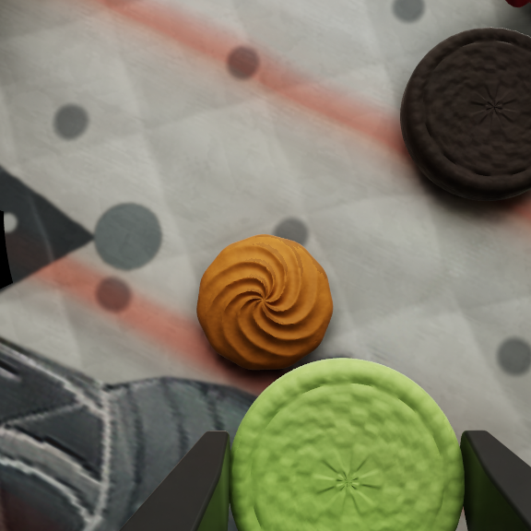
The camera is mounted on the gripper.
(1) Could you work out how far sideways the hand has to go to line up with the orange cookie seen at (262, 298)? Give it in mm. Write numbers in words.
Solution: Fourteen millimetres left.
(2) am I lined up on the dark chocolate cookie seen at (505, 118) to within 30 millimetres
Reply YES or NO.
Solution: NO.
(3) How far must the end effector move forward until its tips are level with the dark chocolate cookie seen at (505, 118)? Give it in mm. Write numbers in words.
Solution: Sixty-eight millimetres.
